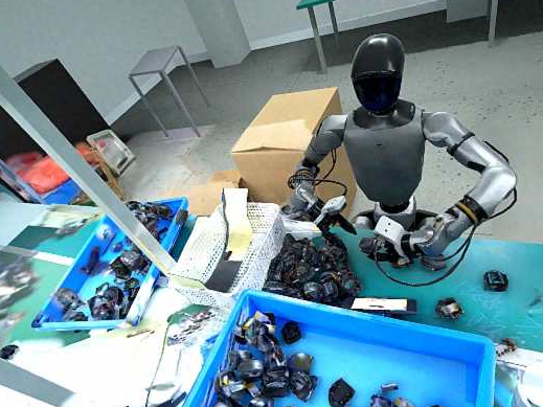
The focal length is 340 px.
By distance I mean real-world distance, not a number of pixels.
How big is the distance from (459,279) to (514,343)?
0.190m

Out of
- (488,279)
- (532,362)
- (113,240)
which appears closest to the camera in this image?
(532,362)

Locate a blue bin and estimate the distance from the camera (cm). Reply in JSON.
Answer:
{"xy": [103, 243], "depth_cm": 147.4}

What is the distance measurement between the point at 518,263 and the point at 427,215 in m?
0.307

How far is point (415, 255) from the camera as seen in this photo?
75.4 centimetres

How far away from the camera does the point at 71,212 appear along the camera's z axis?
1843mm

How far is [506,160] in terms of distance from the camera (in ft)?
2.382

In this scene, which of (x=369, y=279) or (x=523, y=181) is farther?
(x=523, y=181)

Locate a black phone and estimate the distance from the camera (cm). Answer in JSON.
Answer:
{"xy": [390, 309], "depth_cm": 78.1}

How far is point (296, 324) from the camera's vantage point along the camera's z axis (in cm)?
90.3

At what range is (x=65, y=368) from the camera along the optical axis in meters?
1.066

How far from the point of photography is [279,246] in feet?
3.676

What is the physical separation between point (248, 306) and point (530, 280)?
0.716 meters

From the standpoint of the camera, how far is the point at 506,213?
176.8 cm

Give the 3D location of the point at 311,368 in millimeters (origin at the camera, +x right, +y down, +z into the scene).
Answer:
(99, 410, 813)

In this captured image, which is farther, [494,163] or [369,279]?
[369,279]

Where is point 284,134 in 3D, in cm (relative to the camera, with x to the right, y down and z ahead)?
(6.4, -32.9, 164.9)

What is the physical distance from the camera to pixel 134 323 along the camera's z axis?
1110 millimetres

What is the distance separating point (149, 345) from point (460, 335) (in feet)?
2.818

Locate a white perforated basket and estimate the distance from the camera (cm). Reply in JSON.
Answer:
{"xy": [205, 298], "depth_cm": 101.9}
